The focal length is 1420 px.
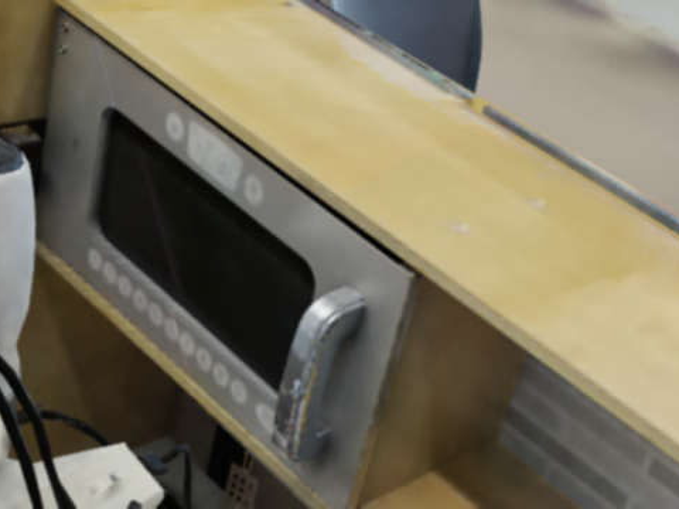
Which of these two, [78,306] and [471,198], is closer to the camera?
[471,198]

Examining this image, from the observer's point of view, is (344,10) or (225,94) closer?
(225,94)

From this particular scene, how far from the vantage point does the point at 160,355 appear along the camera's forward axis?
87.4cm

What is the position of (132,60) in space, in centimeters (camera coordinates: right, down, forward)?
(-12.1, -11.4, 83.1)

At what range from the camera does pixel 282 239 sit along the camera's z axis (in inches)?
30.12

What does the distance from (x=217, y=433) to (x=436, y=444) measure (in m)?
0.35

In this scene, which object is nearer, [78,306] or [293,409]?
[293,409]

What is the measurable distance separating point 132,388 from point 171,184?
0.32 m

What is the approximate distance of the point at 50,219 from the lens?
935 mm

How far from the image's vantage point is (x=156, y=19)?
85.6cm

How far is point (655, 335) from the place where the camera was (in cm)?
66.9

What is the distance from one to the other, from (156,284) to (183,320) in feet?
0.12

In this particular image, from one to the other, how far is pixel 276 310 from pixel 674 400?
251 mm

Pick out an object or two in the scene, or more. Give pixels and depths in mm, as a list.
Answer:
- hanging spatula (231,478): 1027 mm

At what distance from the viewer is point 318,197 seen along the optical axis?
2.409ft

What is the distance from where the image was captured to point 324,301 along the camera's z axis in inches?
28.38

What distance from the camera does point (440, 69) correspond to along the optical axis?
61.02 inches

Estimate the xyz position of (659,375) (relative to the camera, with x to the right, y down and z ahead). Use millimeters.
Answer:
(145, 55, 643)
